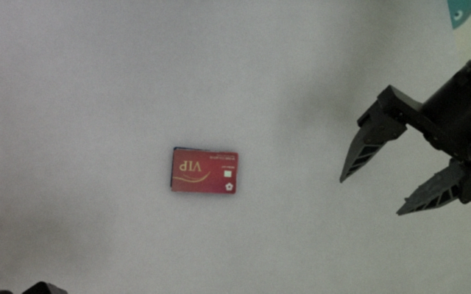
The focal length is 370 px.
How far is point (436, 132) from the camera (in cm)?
31.8
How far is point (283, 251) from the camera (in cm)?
52.2
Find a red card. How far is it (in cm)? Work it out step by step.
Position in the image: (185, 168)
Endpoints: (172, 170), (236, 172)
Size in pixels = √((236 − 172)² + (172 − 170)²) = 64 px
True size ≈ 8.5 cm
Distance from the camera = focal length × true size / size in pixels = 370 × 8.5 / 64 = 49.1 cm
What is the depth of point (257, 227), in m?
0.51
